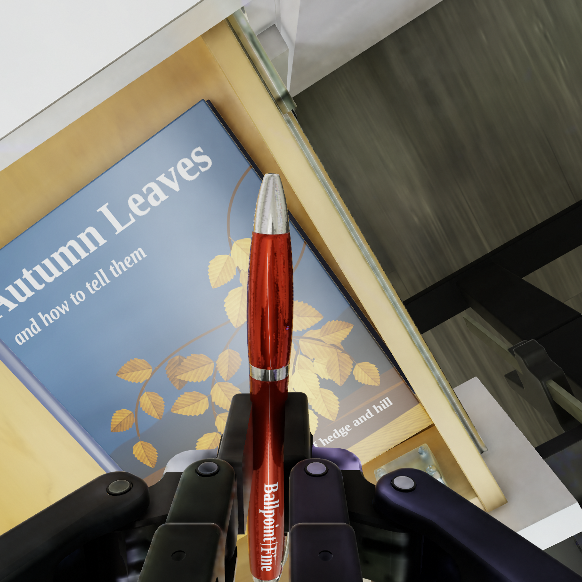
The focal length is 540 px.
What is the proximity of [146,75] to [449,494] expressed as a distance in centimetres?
29.6

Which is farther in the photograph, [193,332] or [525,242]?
[525,242]

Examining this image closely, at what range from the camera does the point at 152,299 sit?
12.39 inches

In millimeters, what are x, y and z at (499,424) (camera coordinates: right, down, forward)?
(143, 92, 371)

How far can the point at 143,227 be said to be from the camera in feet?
0.993

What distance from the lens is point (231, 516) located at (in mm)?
123

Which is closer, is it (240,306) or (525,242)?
(240,306)

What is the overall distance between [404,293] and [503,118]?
380 mm

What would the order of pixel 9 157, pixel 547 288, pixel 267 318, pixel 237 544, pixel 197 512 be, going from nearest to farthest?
pixel 197 512
pixel 267 318
pixel 9 157
pixel 237 544
pixel 547 288

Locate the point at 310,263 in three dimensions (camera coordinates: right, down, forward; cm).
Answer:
(1.1, -1.6, 31.1)

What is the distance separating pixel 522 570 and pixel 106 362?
0.909 ft

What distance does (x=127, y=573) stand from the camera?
115 mm

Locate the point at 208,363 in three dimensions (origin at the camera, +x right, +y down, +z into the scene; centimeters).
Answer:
(-5.0, 4.4, 32.7)

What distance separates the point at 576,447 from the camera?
0.353 m

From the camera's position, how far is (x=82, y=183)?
340 mm

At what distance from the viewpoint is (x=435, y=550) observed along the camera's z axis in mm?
121

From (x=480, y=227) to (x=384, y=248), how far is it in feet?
0.634

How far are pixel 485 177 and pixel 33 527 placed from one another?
1.064 meters

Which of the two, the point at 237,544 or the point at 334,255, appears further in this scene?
the point at 237,544

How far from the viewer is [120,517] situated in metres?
0.110

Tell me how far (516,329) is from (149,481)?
0.575 m

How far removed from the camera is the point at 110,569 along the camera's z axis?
0.115m

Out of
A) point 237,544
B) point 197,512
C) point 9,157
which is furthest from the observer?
point 237,544
